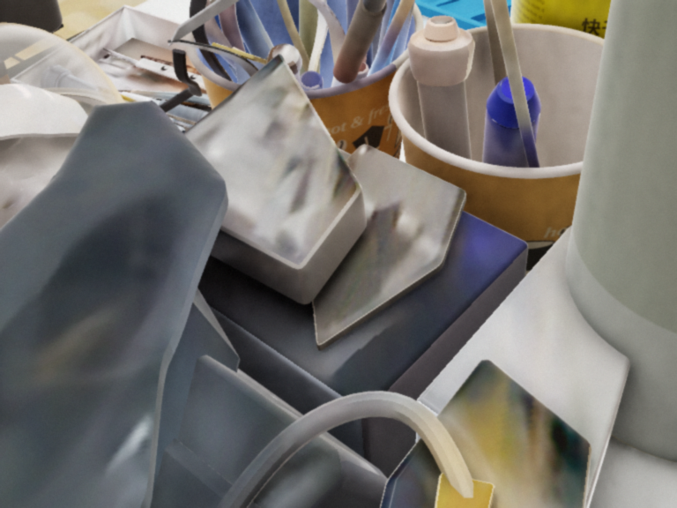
How far away does the glue tube at <440, 40> sit from the point where this was shot?
0.288 metres
What's the depth of the grey block at <294, 211> in this frame?
0.224 metres
How far back from the lens is the thin stick at <519, 102>?
0.230 metres
What distance separates the spot at pixel <165, 238> from the camera?
0.193 metres
Verify: the spot at pixel <82, 33> has smaller depth from the camera than the spot at pixel <398, 250>. (Y/N)
N
Guess how far the spot at pixel <76, 344> is from the lens.
0.175 metres
Which is farther from the spot the photo was taken from, the spot at pixel <421, 243> or the spot at pixel <137, 284>?
The spot at pixel <421, 243>
Less than 0.7 metres from the camera: is that where the spot at pixel <535, 41> is? (Y/N)
Y
